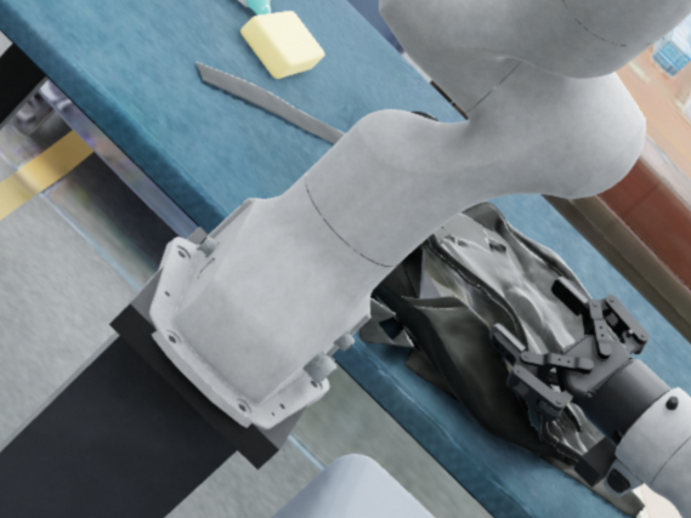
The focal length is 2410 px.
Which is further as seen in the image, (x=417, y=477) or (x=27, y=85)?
(x=417, y=477)

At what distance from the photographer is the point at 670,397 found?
87.23 inches

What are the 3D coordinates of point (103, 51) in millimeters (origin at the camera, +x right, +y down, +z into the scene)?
(-230, -198, 2302)

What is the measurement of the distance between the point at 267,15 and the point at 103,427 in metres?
0.674

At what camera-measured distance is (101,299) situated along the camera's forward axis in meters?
3.660

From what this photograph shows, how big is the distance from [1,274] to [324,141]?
107.3 centimetres

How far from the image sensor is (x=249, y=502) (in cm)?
356.5

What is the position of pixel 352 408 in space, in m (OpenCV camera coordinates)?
(0.012, 0.249, 4.024)

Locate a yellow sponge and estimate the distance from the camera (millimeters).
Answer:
[264,34], 2563 millimeters

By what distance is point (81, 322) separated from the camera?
11.714 ft

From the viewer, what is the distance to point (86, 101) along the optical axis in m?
2.247

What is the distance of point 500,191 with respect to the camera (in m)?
1.965

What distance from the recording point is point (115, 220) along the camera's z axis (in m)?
3.868

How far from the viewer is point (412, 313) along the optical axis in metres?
2.309

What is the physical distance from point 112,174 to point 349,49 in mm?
1248

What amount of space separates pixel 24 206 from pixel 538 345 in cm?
136.6

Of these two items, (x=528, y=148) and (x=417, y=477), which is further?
(x=417, y=477)
